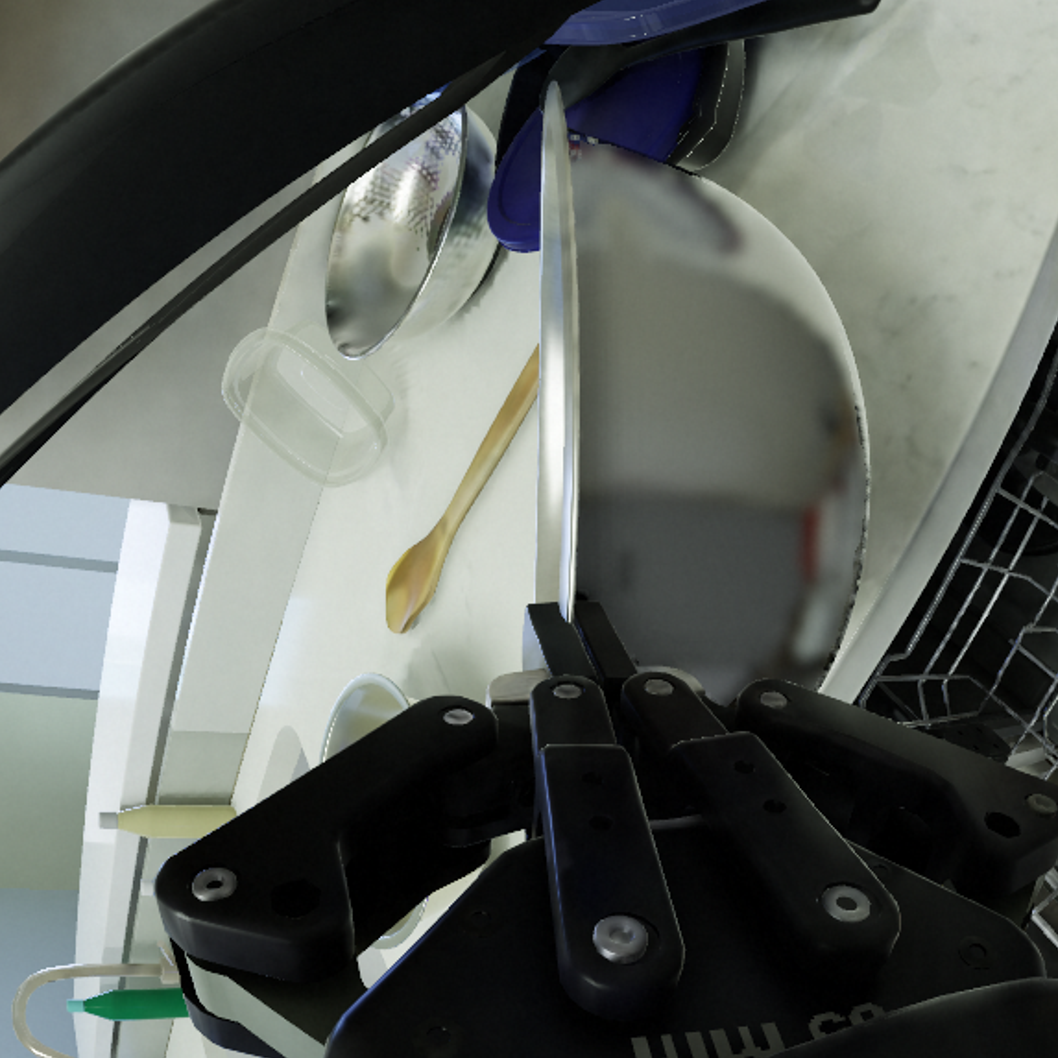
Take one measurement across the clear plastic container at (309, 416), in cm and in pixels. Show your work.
Actual span ≈ 17.3 cm
Edges: (246, 336), (377, 467)
Span in the image = √((377 - 246)² + (467 - 336)²) = 185 px
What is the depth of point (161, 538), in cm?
90.0
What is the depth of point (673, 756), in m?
0.10
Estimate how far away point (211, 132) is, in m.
0.02
